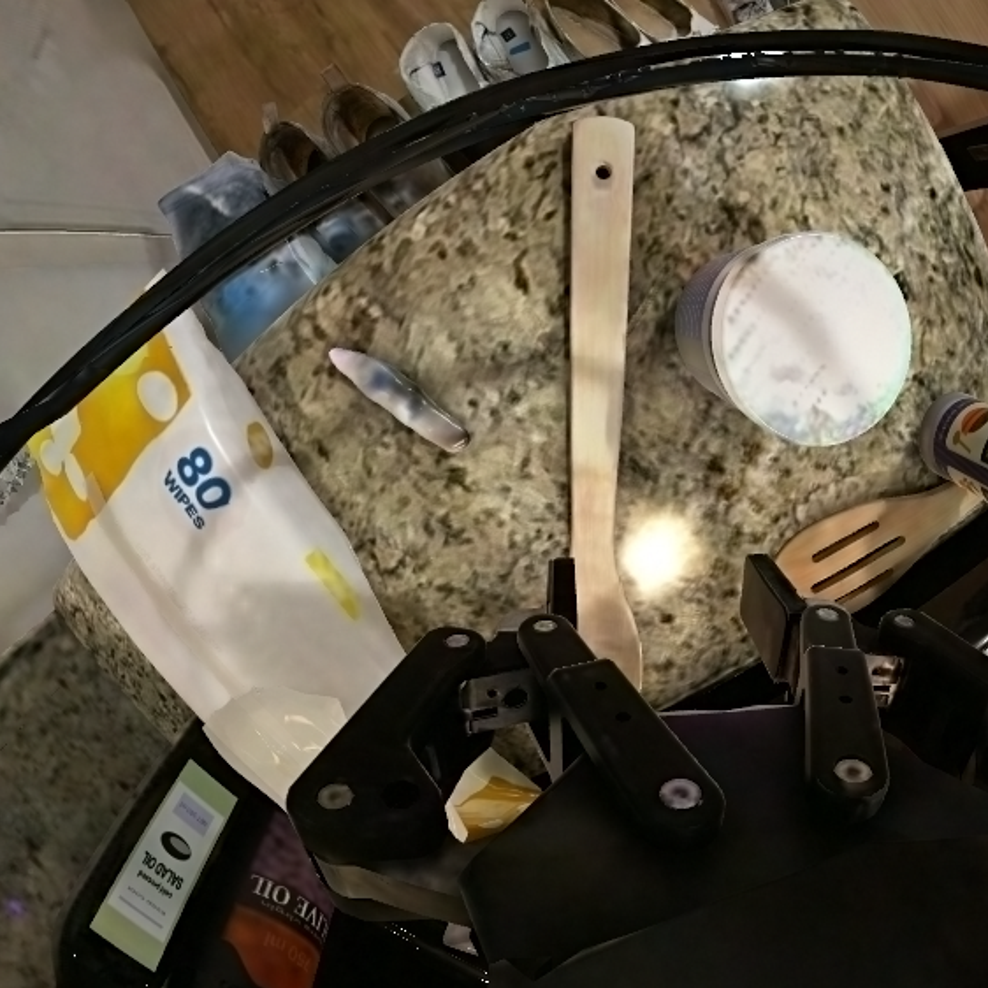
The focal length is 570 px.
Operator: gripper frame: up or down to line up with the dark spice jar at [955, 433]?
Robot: Up
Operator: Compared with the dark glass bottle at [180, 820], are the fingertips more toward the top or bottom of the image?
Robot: Top
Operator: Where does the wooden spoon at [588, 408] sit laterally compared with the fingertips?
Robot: 18 millimeters to the left
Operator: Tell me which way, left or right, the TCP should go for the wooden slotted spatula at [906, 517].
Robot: Right
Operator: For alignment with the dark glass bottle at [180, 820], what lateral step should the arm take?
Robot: 246 millimeters to the left
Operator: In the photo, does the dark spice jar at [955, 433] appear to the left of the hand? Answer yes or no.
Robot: No
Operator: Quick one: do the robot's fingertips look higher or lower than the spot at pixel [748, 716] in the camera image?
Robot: Higher
